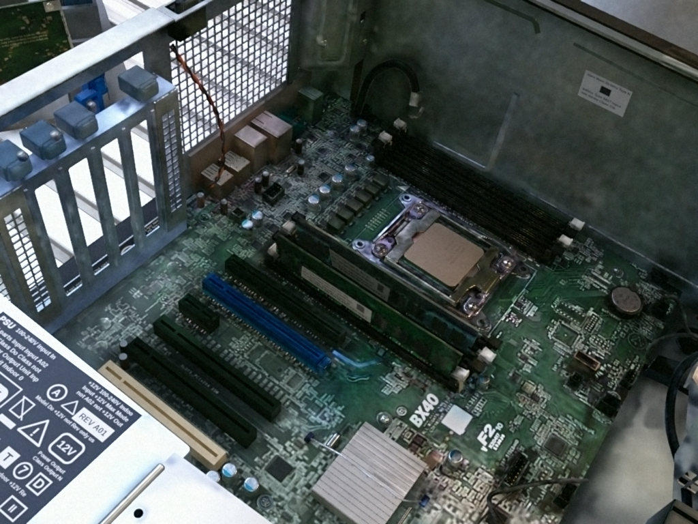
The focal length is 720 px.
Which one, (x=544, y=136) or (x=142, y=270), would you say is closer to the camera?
(x=142, y=270)

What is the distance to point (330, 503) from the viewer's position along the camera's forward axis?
1.199 ft

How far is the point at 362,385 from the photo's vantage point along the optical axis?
0.422 m

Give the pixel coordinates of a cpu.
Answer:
[452, 261]

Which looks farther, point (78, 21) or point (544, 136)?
point (78, 21)

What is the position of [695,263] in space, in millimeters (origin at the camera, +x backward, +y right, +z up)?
(-481, 230, -1)

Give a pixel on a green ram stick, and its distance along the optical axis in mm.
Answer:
(394,291), 439 mm

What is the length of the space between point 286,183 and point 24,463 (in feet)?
1.056

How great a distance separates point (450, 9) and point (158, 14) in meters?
0.200

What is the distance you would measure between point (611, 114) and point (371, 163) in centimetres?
16.9

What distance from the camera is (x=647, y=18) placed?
566mm

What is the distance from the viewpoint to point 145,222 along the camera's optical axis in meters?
0.481

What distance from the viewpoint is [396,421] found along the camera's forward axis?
1.346ft

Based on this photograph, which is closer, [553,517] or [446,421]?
[553,517]

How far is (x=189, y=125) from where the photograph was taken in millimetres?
456

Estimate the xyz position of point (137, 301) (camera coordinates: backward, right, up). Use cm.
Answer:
(-43.9, -12.8, -2.4)

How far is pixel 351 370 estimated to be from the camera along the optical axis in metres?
0.427

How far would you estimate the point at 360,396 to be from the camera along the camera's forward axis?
41.7 centimetres

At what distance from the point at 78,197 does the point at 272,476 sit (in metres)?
0.260
